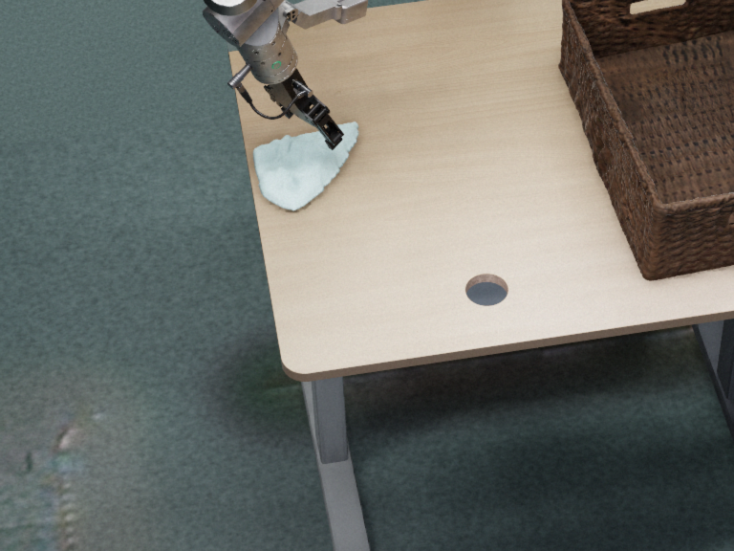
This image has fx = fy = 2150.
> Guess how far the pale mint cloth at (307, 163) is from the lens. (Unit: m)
About 2.62 m from the camera.
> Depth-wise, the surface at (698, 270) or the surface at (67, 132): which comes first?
The surface at (698, 270).
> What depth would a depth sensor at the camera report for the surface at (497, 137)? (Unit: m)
Somewhere near 2.68 m.
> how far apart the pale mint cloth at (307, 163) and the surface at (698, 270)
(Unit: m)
Best guess: 0.49 m.
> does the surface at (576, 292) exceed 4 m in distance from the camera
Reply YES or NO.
NO
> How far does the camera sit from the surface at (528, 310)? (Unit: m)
The camera is 2.49 m from the surface at (528, 310).
